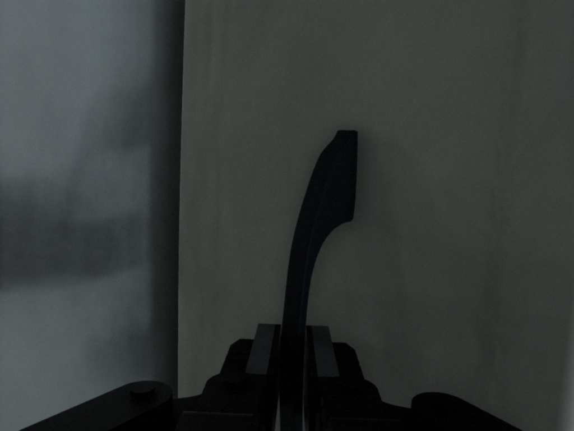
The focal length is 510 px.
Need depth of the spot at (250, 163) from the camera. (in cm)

~18.3 cm.

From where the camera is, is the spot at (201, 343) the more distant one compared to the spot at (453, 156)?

Yes.

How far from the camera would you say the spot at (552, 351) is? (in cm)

~11.7 cm.

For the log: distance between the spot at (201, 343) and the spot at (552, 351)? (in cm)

~13.3 cm.

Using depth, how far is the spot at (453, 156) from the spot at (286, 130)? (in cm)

~5.9 cm.

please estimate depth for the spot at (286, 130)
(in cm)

~17.1 cm.

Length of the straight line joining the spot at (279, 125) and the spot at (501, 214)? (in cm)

~7.9 cm.

